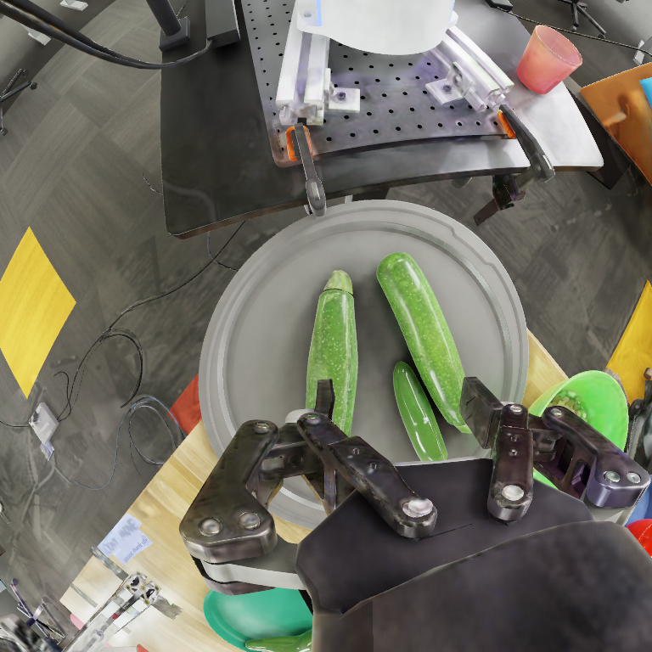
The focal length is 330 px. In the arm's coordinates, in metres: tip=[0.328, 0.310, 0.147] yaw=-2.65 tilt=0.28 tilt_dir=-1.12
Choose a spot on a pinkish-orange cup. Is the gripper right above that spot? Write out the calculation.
Pinkish-orange cup: at (561, 60)
Going straight down, the gripper lands at: (367, 363)
Gap right in the image ≈ 0.249 m
Gap up in the image ≈ 0.355 m
Image right, in the arm's axes = (cos(yaw), sin(yaw)) = (cos(-2.65), sin(-2.65)) = (-0.882, -0.472)
Image up, in the arm's axes = (-sin(yaw), cos(yaw)) = (0.472, -0.882)
Move = gap right * image right + gap up * image up = 0.249 * (-0.882, -0.472) + 0.355 * (0.472, -0.882) = (-0.052, -0.431) m
Target = tip + move = (0.328, 0.310) + (-0.052, -0.431) = (0.276, -0.121) m
Distance to move = sqrt((-0.052)^2 + (-0.431)^2) = 0.434 m
Lined up (within 0.02 m)? 0.434 >= 0.02, so no
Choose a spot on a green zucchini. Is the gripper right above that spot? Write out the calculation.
Green zucchini: at (444, 379)
Going straight down, the gripper lands at: (367, 363)
Gap right in the image ≈ 0.064 m
Gap up in the image ≈ -0.013 m
Image right, in the arm's axes = (cos(yaw), sin(yaw)) = (cos(-2.65), sin(-2.65)) = (-0.882, -0.472)
Image up, in the arm's axes = (-sin(yaw), cos(yaw)) = (0.472, -0.882)
Move = gap right * image right + gap up * image up = 0.064 * (-0.882, -0.472) + (-0.013) * (0.472, -0.882) = (-0.063, -0.019) m
Target = tip + move = (0.328, 0.310) + (-0.063, -0.019) = (0.265, 0.291) m
Distance to move = sqrt((-0.063)^2 + (-0.019)^2) = 0.066 m
Lined up (within 0.02 m)? 0.066 >= 0.02, so no
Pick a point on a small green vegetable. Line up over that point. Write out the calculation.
Small green vegetable: at (433, 451)
Going straight down, the gripper lands at: (367, 363)
Gap right in the image ≈ 0.060 m
Gap up in the image ≈ -0.082 m
Image right, in the arm's axes = (cos(yaw), sin(yaw)) = (cos(-2.65), sin(-2.65)) = (-0.882, -0.472)
Image up, in the arm's axes = (-sin(yaw), cos(yaw)) = (0.472, -0.882)
Move = gap right * image right + gap up * image up = 0.060 * (-0.882, -0.472) + (-0.082) * (0.472, -0.882) = (-0.092, 0.044) m
Target = tip + move = (0.328, 0.310) + (-0.092, 0.044) = (0.236, 0.354) m
Distance to move = sqrt((-0.092)^2 + 0.044^2) = 0.102 m
Already lined up (within 0.02 m)? 0.102 >= 0.02, so no
